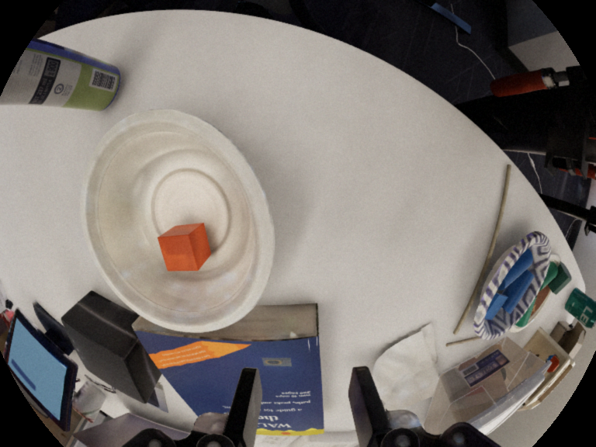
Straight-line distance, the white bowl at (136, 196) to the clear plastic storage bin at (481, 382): 19 inches.
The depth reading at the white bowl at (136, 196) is 6 inches.
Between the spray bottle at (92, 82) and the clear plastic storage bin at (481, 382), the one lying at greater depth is the clear plastic storage bin.
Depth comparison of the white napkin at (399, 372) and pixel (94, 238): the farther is the white napkin at (399, 372).
